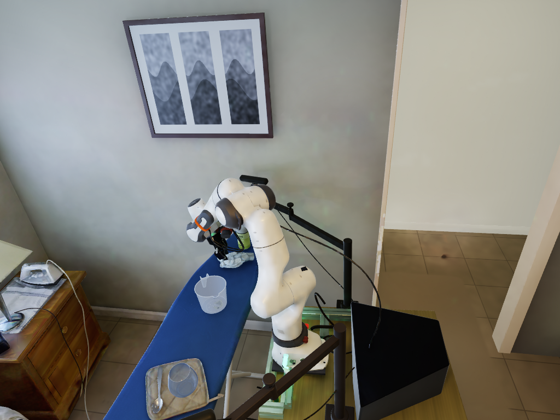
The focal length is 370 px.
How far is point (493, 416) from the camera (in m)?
2.02
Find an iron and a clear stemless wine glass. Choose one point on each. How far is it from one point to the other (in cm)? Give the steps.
Iron: at (50, 270), depth ≈ 214.6 cm
Clear stemless wine glass: at (184, 384), depth ≈ 123.0 cm
Difference across the image ≈ 103.4 cm
Depth difference = 214.6 − 123.0 = 91.6 cm
Straight-line distance = √(difference across the image² + depth difference²) = √(103.4² + 91.6²) = 138.1 cm
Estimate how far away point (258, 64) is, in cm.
166.6
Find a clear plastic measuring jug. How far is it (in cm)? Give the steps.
Pixel: (208, 285)
Edge pixels: (209, 276), (211, 313)
Span in pixels = √((211 − 209)² + (313 − 276)²) = 37 px
True span ≈ 15.9 cm
Depth = focal length × true span / span in pixels = 370 × 15.9 / 37 = 159.0 cm
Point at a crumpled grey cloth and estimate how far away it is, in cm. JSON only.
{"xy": [240, 257], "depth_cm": 179.8}
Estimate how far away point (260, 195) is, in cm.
126.6
